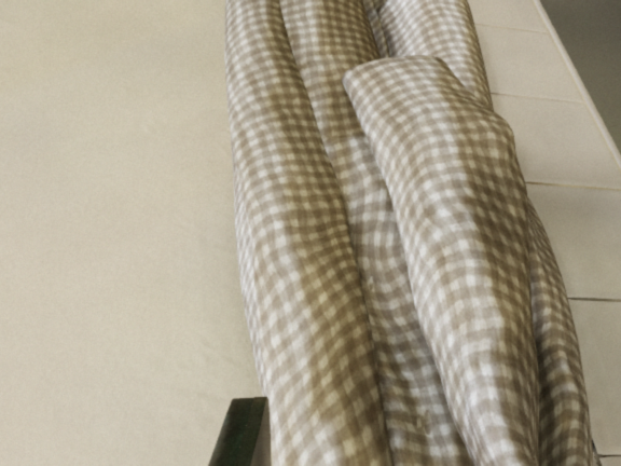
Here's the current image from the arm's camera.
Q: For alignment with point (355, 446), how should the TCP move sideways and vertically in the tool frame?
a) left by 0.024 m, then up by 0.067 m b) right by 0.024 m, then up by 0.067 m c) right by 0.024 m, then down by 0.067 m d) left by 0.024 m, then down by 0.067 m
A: d
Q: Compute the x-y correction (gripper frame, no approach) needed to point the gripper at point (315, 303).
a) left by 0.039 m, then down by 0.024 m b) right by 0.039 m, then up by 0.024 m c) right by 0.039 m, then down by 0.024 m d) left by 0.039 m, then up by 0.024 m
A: a
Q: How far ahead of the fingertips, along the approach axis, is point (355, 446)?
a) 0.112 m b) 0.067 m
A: a
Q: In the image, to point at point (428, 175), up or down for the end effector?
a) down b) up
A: b
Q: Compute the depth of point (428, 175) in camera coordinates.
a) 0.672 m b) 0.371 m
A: b
